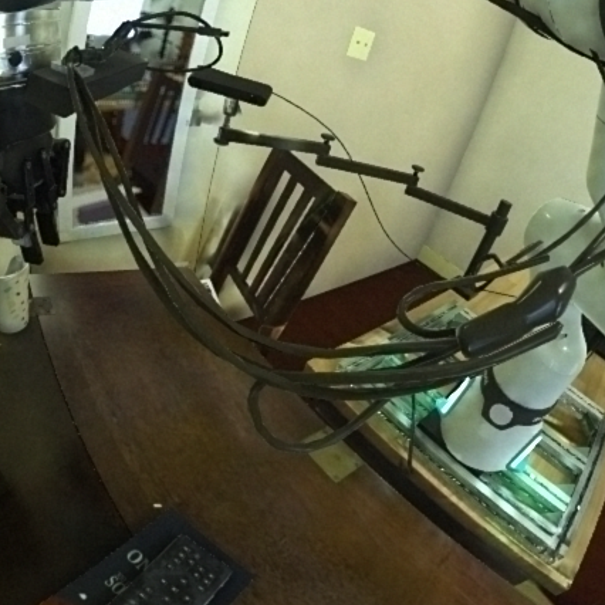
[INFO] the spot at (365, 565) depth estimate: 16.6 inches
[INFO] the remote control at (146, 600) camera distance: 10.7 inches
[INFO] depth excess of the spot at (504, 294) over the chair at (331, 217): 10.0 inches
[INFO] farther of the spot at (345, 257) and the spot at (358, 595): the spot at (345, 257)
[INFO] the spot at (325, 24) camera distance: 43.1 inches
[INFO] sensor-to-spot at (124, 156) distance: 38.6 inches
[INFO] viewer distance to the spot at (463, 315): 35.5 inches
